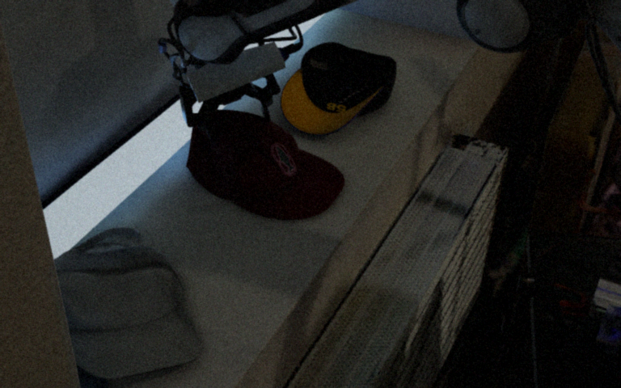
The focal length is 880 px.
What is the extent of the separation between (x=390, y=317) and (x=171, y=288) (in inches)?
16.26

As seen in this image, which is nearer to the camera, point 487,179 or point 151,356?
point 151,356

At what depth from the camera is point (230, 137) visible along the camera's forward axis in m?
1.368

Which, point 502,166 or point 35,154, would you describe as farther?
point 502,166

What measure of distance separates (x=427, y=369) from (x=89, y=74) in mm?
904

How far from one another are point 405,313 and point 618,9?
718 millimetres

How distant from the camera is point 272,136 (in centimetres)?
140.1

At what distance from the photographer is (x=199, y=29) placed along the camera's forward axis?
1.081 m

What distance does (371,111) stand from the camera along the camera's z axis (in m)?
1.592

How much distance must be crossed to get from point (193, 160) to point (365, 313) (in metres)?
0.378

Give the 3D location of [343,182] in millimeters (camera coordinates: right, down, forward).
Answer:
(53, -19, 1438)

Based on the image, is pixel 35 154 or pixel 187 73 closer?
pixel 35 154

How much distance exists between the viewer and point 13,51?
1137mm

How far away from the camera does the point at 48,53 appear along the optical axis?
120.0 cm

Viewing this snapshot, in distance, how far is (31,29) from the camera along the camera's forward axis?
1157 mm

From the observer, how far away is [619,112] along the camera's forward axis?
2.684ft

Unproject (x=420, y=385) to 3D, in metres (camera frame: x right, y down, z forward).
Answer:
(0.217, 0.381, 1.750)
